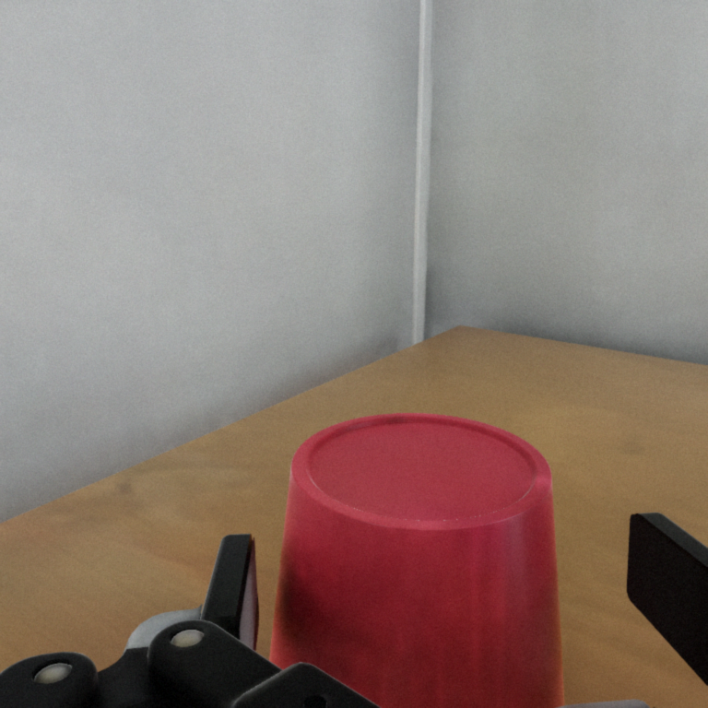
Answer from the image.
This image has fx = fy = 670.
The forward offset of point (634, 677) from the gripper's fingertips along the gripper's pointing direction is 15 mm.
From the current fingertip position, point (573, 279) is reached by moving 196 mm to the right, 43 mm up and 392 mm forward.
The left/right gap between the gripper fingers and point (634, 677) measures 63 mm to the right.
Ignoring sideways offset, point (548, 362) is ahead of the fingertips along the tool axis by 306 mm.
The TCP must translate sideways to align with point (548, 362), by 145 mm to the right.
